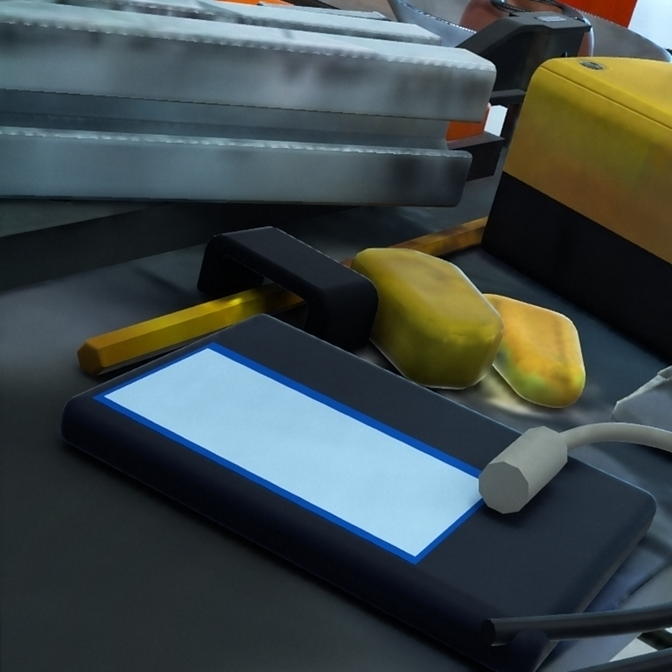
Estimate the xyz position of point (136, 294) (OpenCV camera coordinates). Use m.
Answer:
(-0.043, -0.009, 0.314)

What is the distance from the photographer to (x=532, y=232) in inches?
15.06

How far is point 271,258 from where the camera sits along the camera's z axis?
0.31 meters

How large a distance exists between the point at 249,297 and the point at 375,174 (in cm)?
6.6

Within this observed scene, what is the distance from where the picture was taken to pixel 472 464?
25.9 cm

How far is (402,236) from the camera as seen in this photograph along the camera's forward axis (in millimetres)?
393

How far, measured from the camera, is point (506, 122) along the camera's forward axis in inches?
19.99

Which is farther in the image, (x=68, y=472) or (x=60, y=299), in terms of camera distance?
(x=60, y=299)

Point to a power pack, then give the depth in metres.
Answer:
[318, 474], 0.241 metres

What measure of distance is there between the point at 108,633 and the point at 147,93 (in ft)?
0.47

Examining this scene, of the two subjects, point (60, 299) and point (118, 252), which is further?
point (118, 252)

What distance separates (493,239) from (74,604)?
0.692 ft

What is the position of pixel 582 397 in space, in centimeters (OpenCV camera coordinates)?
(5.5, 1.4, 32.4)

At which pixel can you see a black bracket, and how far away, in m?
(332, 304), 0.300 m

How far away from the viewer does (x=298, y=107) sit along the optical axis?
33.8cm

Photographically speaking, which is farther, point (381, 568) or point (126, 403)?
point (126, 403)

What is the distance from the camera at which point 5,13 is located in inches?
11.37

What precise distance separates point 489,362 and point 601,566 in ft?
0.26

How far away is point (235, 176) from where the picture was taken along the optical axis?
337 mm
